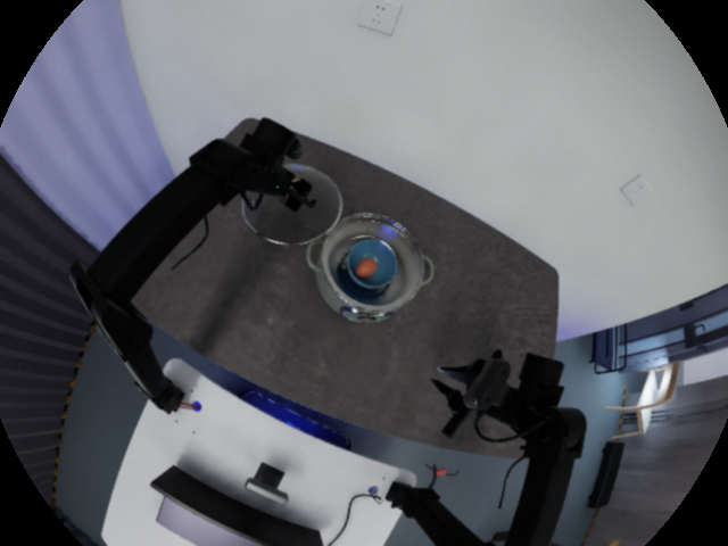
depth from camera for point x=385, y=449
[A] 27.6 in [B] 48.4 in
B
Work out how far point x=92, y=406 is from the camera's viewpoint.
[A] 33.5 in [B] 53.4 in [C] 21.0 in [D] 85.1 in
A
How far off is point x=164, y=391 from whoever took this picture?
[A] 15.2 in [B] 5.5 in [C] 9.1 in [D] 25.4 in
A
